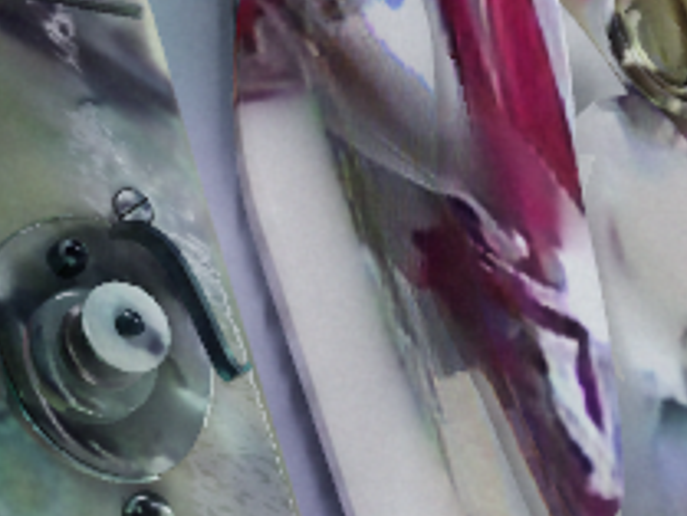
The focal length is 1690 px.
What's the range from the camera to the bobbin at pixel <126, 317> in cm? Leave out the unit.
35.5
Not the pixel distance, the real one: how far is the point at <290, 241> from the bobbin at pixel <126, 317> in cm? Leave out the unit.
37.9
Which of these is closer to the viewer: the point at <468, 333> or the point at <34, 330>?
point at <34, 330>
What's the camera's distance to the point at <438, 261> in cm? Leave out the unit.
73.6
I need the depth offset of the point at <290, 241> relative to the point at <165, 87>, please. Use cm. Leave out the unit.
31.2
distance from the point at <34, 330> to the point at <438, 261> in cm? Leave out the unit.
39.2
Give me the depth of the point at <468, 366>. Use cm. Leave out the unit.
72.3
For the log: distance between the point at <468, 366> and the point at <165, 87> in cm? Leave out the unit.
33.0
